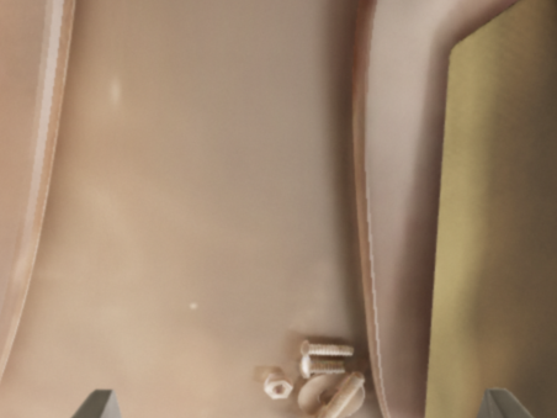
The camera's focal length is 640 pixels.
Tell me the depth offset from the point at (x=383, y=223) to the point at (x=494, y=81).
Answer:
-2.6cm
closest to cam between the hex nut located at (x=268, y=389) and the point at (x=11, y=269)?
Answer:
The point at (x=11, y=269)
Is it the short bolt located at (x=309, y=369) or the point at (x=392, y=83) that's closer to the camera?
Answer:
The point at (x=392, y=83)
